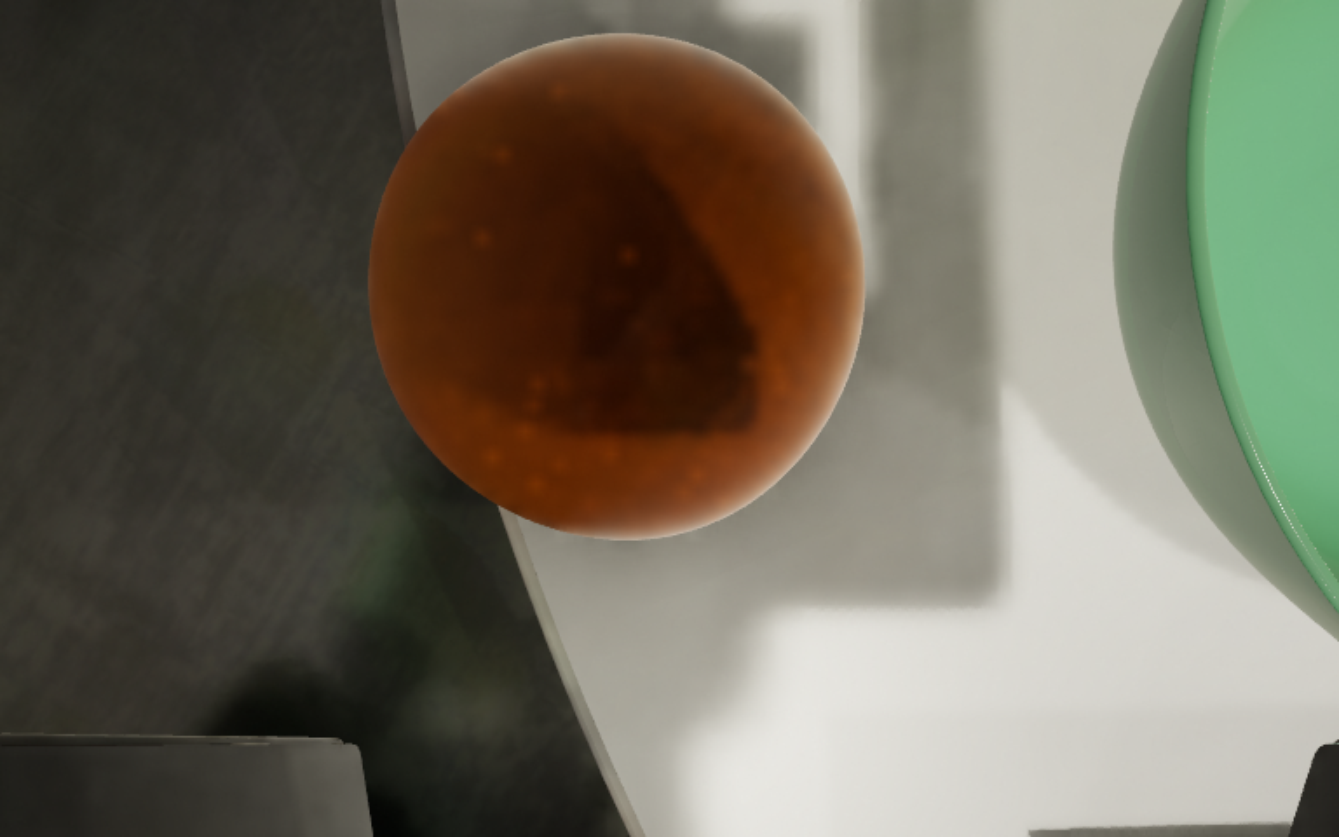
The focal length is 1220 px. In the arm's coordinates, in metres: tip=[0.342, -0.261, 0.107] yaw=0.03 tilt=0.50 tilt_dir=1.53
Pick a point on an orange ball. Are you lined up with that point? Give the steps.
Orange ball: at (659, 274)
Spot straight below the gripper: (720, 603)
Error right in the image ~ -0.013 m
Error up in the image ~ 0.047 m
Image right, in the arm's axes = (cos(yaw), sin(yaw)) = (cos(0.03), sin(0.03)) = (1.000, 0.030)
Image up, in the arm's axes = (-sin(yaw), cos(yaw)) = (-0.030, 1.000)
Move = error right * image right + error up * image up = -0.013 * (1.000, 0.030) + 0.047 * (-0.030, 1.000) = (-0.014, 0.047) m
Target = tip + move = (0.342, -0.261) + (-0.014, 0.047) = (0.328, -0.214) m
Distance to move = sqrt((-0.014)**2 + 0.047**2) = 0.049 m
Lined up (within 0.02 m)? 0.049 >= 0.02, so no
